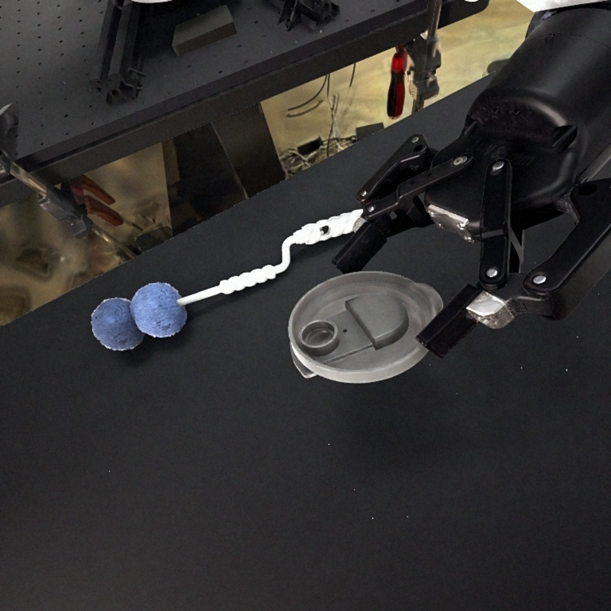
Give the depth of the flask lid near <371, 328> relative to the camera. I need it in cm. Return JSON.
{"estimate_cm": 19}
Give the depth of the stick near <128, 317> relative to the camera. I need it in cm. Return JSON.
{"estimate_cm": 35}
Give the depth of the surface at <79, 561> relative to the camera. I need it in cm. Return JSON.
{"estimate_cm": 32}
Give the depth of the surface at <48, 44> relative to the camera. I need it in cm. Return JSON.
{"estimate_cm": 45}
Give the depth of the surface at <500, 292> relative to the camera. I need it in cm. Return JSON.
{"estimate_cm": 15}
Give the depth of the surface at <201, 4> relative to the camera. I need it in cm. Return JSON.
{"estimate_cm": 43}
